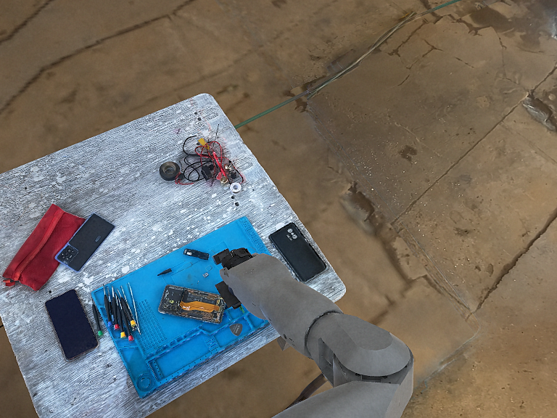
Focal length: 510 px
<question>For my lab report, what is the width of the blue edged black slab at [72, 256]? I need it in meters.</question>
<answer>0.08</answer>
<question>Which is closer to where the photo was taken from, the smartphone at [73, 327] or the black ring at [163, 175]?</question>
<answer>smartphone</answer>
